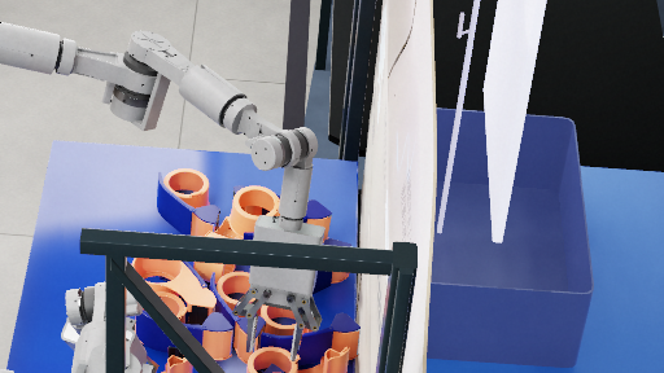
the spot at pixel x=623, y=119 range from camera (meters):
3.51
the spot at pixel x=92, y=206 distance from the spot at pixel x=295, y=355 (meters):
0.53
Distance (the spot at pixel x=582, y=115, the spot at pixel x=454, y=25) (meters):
0.34
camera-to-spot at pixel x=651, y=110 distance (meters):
3.54
